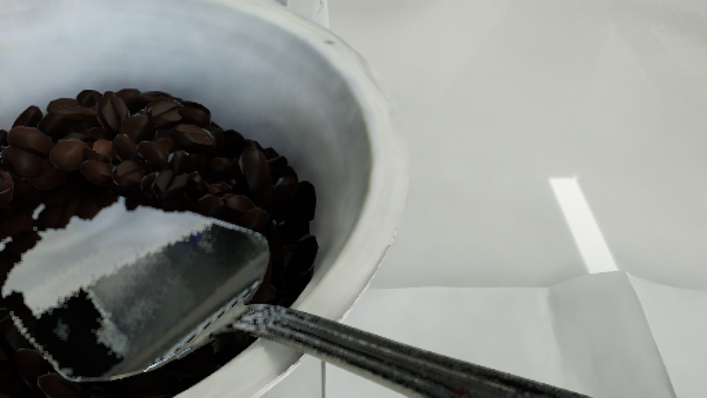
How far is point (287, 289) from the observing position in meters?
0.145

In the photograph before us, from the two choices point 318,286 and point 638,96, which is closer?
point 318,286

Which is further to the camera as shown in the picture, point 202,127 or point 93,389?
point 202,127

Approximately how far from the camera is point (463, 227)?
20.7 cm

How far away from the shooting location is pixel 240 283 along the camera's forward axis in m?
0.133

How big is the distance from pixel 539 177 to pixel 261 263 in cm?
12.1

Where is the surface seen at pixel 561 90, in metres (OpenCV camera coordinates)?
(0.080, -0.042, 0.267)

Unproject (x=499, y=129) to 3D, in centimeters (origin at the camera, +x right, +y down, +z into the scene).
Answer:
(5.2, -2.5, 24.6)

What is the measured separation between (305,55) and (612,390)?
109 mm

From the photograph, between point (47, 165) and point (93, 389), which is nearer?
point (93, 389)

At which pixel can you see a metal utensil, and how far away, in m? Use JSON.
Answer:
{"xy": [144, 311], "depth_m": 0.131}

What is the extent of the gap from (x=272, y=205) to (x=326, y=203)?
0.016 meters

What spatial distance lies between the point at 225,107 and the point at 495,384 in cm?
13.4

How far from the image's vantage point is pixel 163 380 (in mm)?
124

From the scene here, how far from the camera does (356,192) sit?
0.141 metres

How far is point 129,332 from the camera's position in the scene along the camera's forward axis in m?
0.127

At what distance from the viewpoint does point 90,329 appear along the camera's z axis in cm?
12.9

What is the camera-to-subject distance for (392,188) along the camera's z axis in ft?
0.433
